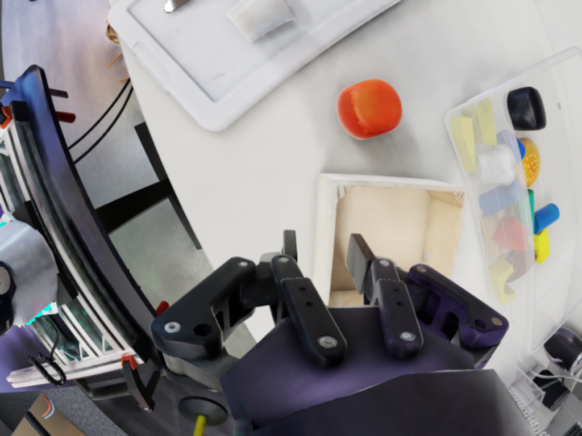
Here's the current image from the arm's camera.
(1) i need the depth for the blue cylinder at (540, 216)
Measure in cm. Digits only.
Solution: 27.2
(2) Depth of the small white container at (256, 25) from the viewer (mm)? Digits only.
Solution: 186
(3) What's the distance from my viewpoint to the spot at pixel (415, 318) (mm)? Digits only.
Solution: 83
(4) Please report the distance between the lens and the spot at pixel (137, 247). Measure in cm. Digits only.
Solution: 114.0
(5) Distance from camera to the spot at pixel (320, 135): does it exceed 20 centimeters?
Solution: yep
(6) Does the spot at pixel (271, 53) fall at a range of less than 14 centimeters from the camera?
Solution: nope
